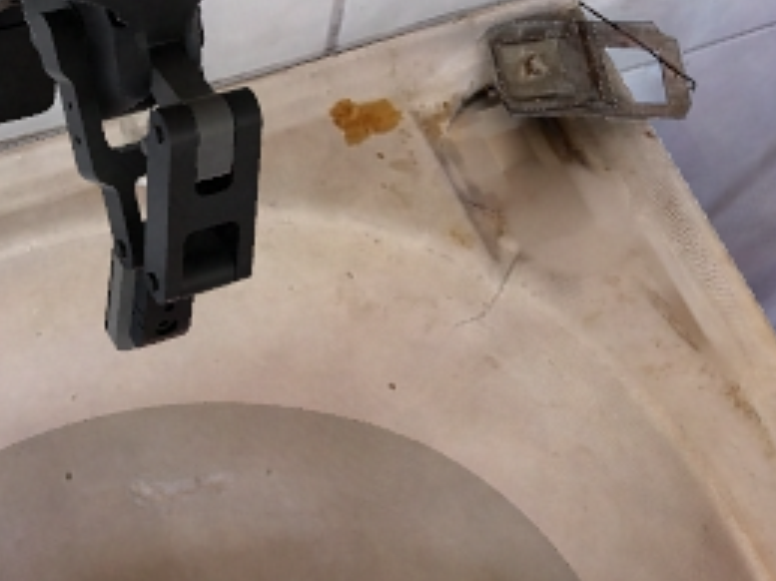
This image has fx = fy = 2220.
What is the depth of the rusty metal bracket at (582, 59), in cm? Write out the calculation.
Physical span ≈ 9.7 cm
Opposite edges: (492, 59), (683, 59)
Span in pixels = 683 − 492 = 191 px
Depth = focal length × physical span / span in pixels = 2220 × 9.7 / 191 = 112.7 cm
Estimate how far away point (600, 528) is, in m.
1.072
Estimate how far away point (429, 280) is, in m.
1.042
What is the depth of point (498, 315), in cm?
104.3
